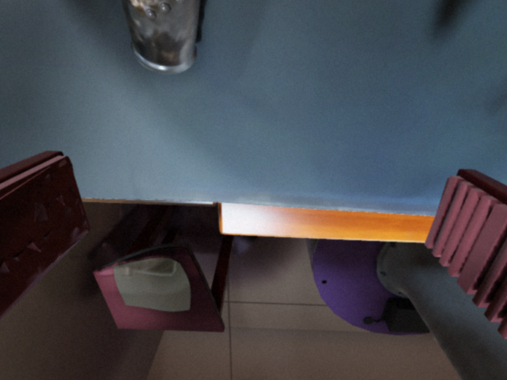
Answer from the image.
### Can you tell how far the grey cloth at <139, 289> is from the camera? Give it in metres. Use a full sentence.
The distance from the camera to the grey cloth at <139, 289> is 0.614 metres.

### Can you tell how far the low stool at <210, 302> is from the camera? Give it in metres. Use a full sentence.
The distance from the camera to the low stool at <210, 302> is 0.652 metres.

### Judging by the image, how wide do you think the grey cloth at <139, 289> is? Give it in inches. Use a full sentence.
The grey cloth at <139, 289> has a width of 6.2 inches.

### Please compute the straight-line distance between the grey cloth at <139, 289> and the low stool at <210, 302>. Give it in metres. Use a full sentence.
The grey cloth at <139, 289> and the low stool at <210, 302> sit about 0.151 metres from each other.

